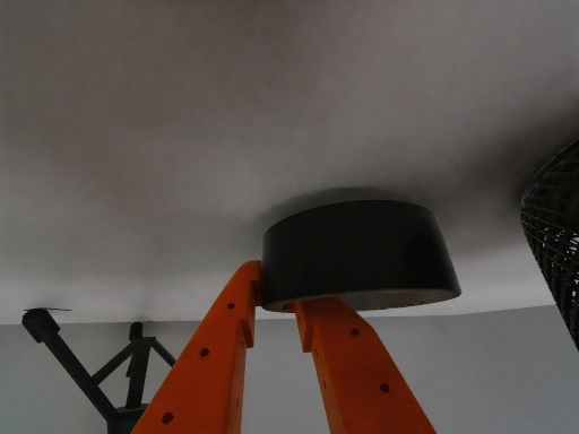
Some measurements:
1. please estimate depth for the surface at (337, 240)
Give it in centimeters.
That's 4.8 cm.
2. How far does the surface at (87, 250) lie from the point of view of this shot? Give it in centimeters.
Somewhere near 8.5 cm.
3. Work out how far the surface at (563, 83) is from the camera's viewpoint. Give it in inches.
Close to 1.4 in.
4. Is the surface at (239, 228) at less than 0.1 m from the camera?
yes
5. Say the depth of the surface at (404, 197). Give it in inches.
It's 2.4 in away.
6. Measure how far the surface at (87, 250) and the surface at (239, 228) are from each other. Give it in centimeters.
Approximately 5.5 cm.
